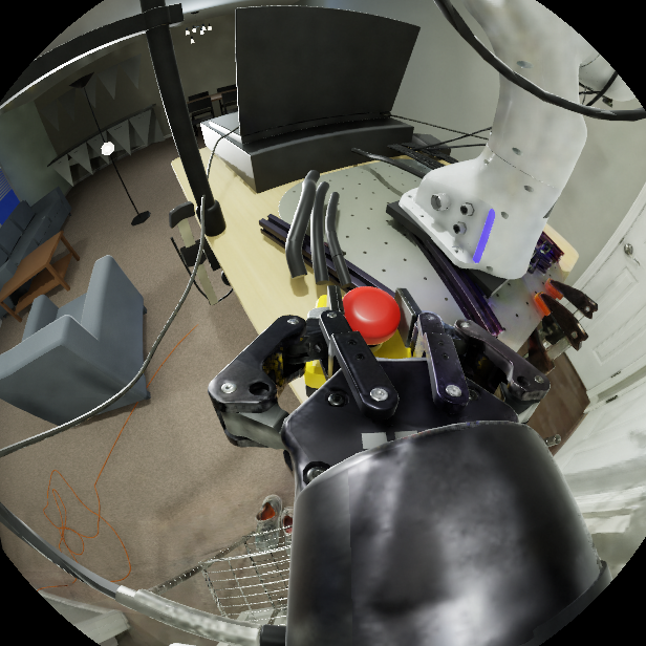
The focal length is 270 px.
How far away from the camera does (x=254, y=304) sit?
0.32 m

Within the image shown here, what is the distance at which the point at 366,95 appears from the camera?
45.2 centimetres

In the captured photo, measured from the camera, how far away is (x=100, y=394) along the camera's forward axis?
101.4cm

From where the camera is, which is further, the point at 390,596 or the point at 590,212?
the point at 590,212

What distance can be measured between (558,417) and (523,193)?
70.39 inches

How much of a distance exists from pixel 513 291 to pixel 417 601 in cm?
42.2

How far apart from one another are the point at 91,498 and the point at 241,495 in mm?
1044

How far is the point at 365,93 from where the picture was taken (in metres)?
0.45

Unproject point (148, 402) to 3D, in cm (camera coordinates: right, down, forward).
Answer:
(-102.9, 46.7, 130.3)

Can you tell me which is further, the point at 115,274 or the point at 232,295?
the point at 232,295

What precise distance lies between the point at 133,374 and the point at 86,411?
451 mm

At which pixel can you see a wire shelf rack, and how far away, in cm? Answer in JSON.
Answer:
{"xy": [176, 581], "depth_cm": 33.3}

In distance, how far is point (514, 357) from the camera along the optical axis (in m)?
0.10

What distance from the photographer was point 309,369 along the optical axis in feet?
0.56

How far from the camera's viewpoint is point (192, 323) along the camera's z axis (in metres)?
1.59

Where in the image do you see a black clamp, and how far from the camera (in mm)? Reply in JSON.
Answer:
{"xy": [547, 303], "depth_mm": 306}

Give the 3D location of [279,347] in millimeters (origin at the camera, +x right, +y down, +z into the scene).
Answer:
(-18, 10, 107)

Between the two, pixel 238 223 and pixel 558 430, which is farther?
pixel 558 430

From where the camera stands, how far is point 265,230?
0.38 m
